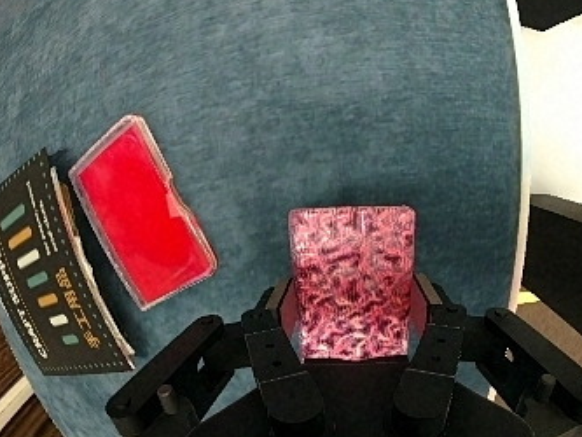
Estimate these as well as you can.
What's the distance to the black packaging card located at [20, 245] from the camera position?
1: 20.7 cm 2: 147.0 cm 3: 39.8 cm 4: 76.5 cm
1: 20.7 cm
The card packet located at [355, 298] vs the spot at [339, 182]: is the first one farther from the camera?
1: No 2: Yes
1: No
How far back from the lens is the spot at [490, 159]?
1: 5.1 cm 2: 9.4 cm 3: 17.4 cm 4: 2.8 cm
3: 17.4 cm
